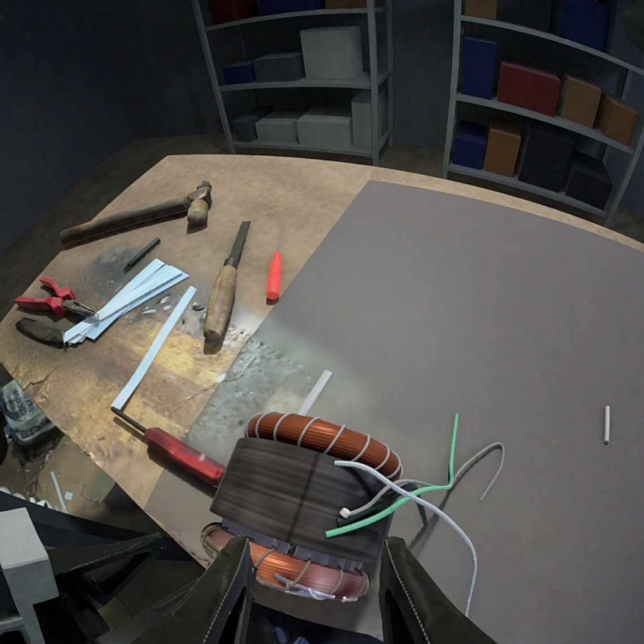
When you look at this photo, can you tell me which of the two, the hammer at (195, 207) or the red tool handle at (167, 447), is positioned farther away from the camera that took it?
Answer:
The hammer.
Estimate the extra distance from the camera to the red handled pliers at (66, 300) compared with the pale grey wire at (400, 491).
Answer:
23.8 centimetres.
What's the range from the camera to the spot at pixel (533, 486)?
Answer:
23.2 centimetres.
Say how far the spot at pixel (259, 304) is from the red tool handle at (167, 447).
Answer:
18.0 centimetres.
